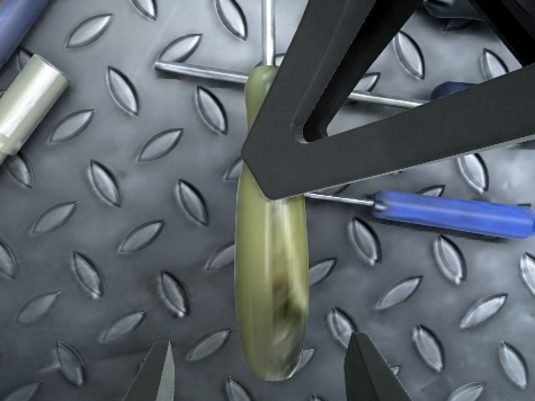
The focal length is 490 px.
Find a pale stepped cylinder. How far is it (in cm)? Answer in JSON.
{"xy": [27, 115], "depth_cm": 23.0}
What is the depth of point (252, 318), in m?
0.115
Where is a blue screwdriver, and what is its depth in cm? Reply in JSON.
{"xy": [8, 27], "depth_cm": 23.1}
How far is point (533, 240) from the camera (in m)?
0.254
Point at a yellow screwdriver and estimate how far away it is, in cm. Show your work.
Position in the image: (265, 342)
Endpoints: (234, 270), (308, 270)
Apparent span = 308 - 234 = 74 px
Real span ~ 1.8 cm
Depth = focal length * real span / apparent span = 490 * 1.8 / 74 = 11.9 cm
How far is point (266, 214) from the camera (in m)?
0.114
